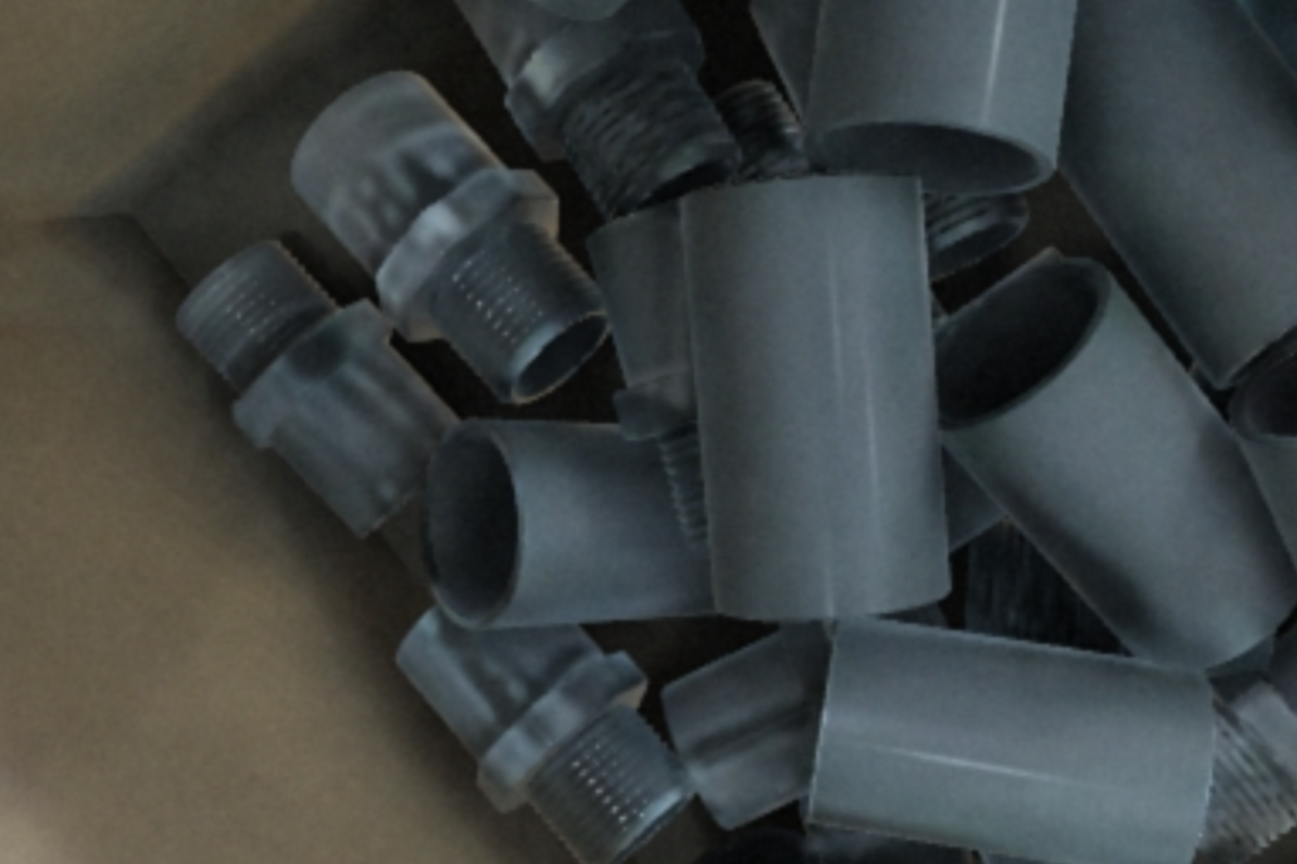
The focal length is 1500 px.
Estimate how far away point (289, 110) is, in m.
0.24
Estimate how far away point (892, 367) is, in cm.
16.4
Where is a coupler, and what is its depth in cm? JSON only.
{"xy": [1092, 425], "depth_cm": 17.0}
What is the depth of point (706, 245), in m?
0.17
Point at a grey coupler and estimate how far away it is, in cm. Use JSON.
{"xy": [1051, 730], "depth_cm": 18.5}
